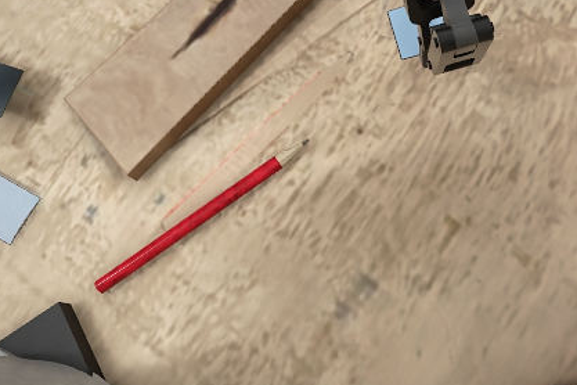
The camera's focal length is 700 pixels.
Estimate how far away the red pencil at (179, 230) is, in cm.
43.2
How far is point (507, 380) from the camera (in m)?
0.37
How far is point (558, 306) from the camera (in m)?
0.38
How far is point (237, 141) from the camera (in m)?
0.45
